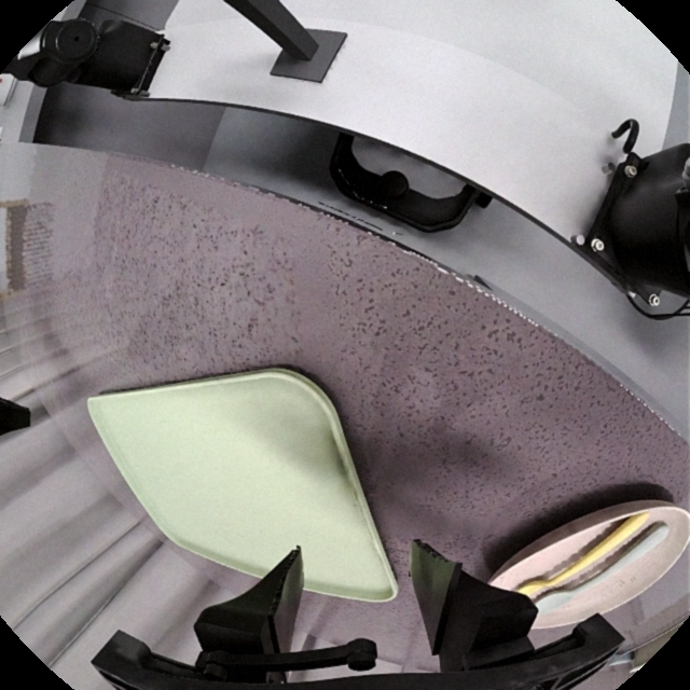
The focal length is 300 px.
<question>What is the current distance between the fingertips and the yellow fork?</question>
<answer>19 centimetres</answer>
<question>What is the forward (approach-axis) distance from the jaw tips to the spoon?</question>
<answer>4 centimetres</answer>
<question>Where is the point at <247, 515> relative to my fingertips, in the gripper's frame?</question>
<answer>left: 10 centimetres, down: 7 centimetres, forward: 13 centimetres</answer>
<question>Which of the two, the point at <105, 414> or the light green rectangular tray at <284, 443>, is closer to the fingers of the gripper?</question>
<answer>the light green rectangular tray</answer>
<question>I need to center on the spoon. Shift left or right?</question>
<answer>right</answer>
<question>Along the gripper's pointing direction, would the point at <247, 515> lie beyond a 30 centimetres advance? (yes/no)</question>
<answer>no</answer>
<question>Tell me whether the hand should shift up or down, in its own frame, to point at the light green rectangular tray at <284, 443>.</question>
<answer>up</answer>
